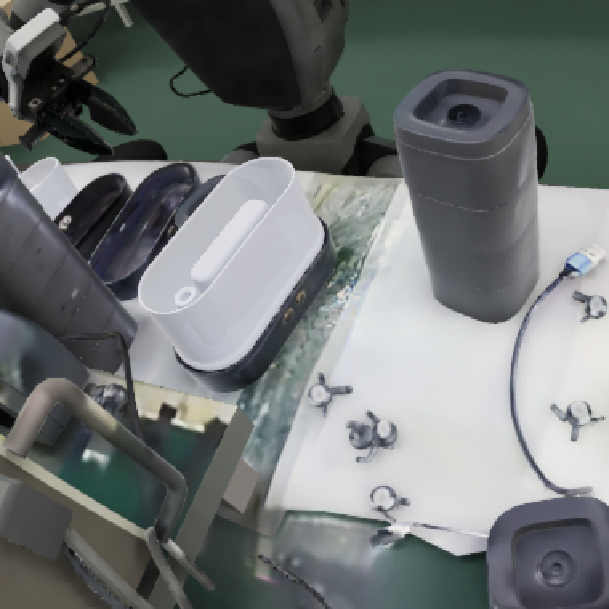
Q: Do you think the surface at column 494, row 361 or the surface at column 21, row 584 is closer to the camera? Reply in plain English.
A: The surface at column 21, row 584 is nearer the lens.
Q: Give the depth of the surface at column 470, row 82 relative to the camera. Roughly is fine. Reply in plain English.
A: I'd say 14 in.
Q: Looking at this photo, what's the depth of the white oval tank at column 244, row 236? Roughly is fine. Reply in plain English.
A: I'd estimate 18 in.
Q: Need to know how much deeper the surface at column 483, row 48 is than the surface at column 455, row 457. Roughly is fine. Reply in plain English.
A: 66 in.
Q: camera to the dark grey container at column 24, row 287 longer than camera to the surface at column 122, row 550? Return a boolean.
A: true
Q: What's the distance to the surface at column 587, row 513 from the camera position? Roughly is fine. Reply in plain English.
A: 11 in.
